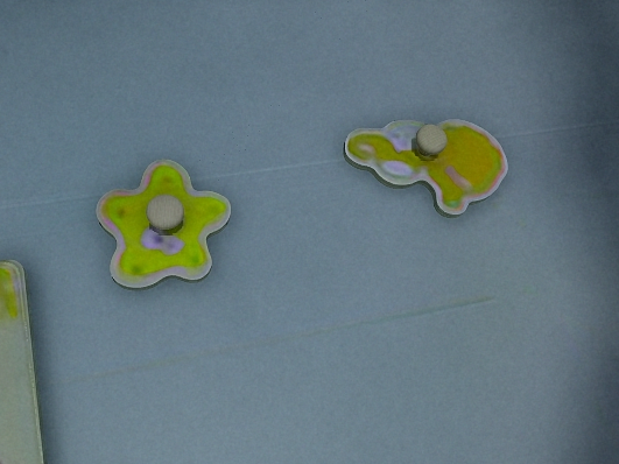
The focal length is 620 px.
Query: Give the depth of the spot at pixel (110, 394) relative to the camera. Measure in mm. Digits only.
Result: 205
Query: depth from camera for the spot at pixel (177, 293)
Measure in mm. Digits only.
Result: 222
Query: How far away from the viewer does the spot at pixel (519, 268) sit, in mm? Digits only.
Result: 250
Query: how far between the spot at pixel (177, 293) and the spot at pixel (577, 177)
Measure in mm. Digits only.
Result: 181
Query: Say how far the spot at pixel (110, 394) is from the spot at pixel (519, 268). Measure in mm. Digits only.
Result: 163
